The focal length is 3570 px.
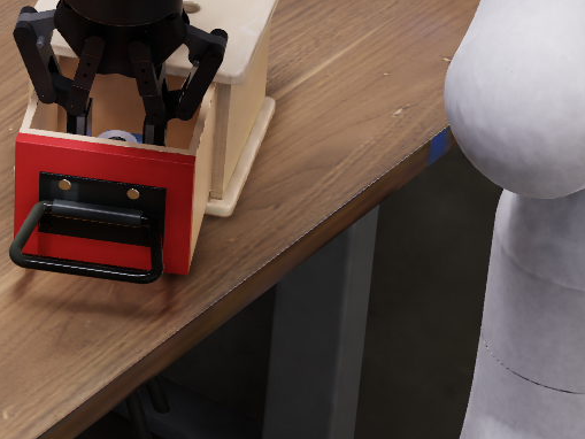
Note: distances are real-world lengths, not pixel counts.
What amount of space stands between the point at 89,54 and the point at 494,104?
1.641 feet

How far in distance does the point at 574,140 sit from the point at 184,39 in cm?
49.8

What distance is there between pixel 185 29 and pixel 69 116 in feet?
0.34

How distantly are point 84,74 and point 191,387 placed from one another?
1.42 metres

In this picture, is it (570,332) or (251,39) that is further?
(251,39)

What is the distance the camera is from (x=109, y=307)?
2252 millimetres

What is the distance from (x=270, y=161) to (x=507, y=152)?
2.103ft

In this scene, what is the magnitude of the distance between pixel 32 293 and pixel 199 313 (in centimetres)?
10.6

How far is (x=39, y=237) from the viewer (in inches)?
89.85

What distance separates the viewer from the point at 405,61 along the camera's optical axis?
8.347 ft

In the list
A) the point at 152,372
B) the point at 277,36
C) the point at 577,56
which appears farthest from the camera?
the point at 277,36

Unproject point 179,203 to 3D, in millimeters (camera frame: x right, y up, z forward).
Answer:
(-71, 10, 2250)

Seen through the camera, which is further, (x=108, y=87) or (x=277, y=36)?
(x=277, y=36)

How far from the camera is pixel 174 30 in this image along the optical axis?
2.21m

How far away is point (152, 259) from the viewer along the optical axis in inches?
87.62

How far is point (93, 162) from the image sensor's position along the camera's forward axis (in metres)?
2.24

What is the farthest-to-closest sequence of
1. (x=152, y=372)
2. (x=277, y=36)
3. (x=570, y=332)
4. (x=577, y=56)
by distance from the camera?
1. (x=277, y=36)
2. (x=152, y=372)
3. (x=570, y=332)
4. (x=577, y=56)

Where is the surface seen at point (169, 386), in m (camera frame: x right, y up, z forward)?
(-0.125, -0.170, 3.630)

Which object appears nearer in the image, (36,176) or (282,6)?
(36,176)

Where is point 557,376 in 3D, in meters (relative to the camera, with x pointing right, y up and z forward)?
(0.143, -0.085, 1.929)

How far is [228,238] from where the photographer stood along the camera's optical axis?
2331 mm

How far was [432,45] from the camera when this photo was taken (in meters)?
2.57

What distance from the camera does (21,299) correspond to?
7.389ft
